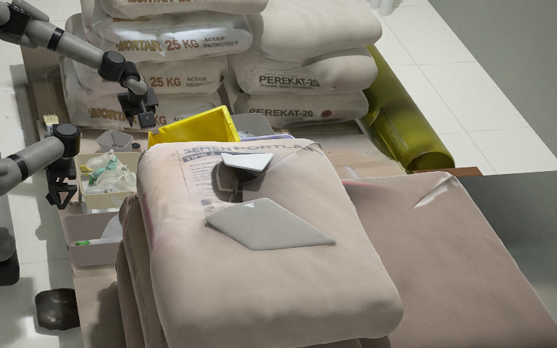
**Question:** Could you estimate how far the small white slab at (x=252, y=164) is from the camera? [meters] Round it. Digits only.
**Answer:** 2.6

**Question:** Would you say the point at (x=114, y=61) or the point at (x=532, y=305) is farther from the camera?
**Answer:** point at (x=114, y=61)

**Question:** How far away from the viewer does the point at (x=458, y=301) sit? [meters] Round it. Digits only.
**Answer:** 2.6

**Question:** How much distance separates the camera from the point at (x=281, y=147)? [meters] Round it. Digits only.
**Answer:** 2.7

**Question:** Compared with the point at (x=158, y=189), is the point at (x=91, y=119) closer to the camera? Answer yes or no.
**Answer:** No

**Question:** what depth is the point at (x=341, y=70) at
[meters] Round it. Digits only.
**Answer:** 3.6

